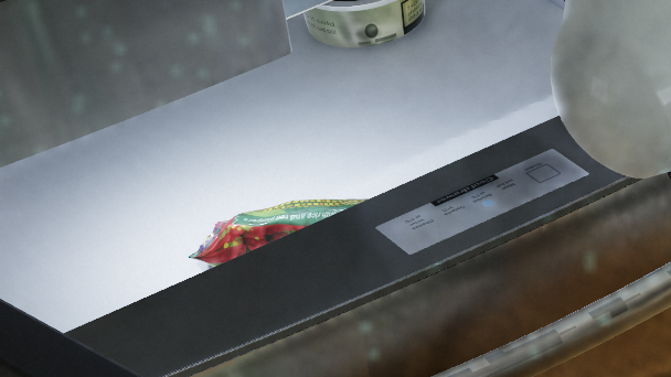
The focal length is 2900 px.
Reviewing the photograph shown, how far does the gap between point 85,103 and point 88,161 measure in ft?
1.091

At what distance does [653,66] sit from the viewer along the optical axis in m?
1.510

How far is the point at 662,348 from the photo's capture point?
208.1 cm

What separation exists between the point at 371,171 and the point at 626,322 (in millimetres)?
432

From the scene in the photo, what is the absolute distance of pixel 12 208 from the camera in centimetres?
238.4

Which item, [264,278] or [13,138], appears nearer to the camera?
[264,278]

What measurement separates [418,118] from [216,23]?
327 mm

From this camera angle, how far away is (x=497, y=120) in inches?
93.87

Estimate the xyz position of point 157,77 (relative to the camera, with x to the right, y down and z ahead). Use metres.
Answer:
(-0.130, -0.081, 2.120)

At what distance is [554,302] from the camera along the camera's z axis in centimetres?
200.6

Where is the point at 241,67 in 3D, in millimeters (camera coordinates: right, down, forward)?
(-70, -90, 2152)

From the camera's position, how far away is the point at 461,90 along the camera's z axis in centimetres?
243.4

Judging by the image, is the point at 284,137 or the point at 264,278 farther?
the point at 284,137

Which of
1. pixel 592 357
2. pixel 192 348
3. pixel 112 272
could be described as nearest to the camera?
pixel 192 348

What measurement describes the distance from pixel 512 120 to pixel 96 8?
448 mm

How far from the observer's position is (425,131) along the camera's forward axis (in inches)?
93.94

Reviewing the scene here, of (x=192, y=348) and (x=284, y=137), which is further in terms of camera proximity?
(x=284, y=137)

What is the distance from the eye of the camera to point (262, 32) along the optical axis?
2.149 meters

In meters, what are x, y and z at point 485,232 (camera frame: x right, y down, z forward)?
(0.101, 0.029, 1.960)

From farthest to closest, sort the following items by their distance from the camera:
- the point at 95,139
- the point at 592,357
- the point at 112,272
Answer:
the point at 95,139 > the point at 112,272 > the point at 592,357

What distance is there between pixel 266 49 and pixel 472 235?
280mm

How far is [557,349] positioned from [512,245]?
3.14 inches

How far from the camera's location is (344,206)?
2218 mm
